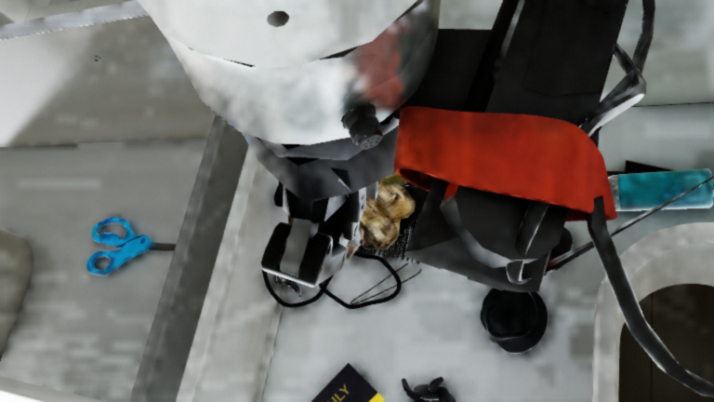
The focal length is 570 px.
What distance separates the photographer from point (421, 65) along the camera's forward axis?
0.596ft

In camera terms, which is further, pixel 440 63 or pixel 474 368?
pixel 474 368

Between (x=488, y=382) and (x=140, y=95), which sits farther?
(x=140, y=95)

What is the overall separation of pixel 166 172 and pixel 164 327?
0.23m

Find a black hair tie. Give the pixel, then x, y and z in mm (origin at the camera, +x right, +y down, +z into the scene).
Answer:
[323, 289], at (-29, 77, 495)

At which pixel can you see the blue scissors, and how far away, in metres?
[132, 248], 0.612 metres

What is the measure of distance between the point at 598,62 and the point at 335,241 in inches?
6.34

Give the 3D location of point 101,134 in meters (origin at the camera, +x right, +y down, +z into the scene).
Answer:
(-0.308, -0.080, 0.692)

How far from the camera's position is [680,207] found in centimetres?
39.9

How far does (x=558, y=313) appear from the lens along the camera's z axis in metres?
0.41

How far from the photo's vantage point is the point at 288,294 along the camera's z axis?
1.679 feet

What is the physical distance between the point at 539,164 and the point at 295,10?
0.280 feet

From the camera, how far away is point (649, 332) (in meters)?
0.16

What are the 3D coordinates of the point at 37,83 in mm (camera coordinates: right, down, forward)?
(-330, -122, 592)

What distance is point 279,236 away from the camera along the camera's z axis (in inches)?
10.29

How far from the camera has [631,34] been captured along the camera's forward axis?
382 millimetres

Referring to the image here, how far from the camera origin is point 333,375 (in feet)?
1.52

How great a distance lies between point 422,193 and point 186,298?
220mm

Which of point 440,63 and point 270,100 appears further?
point 440,63
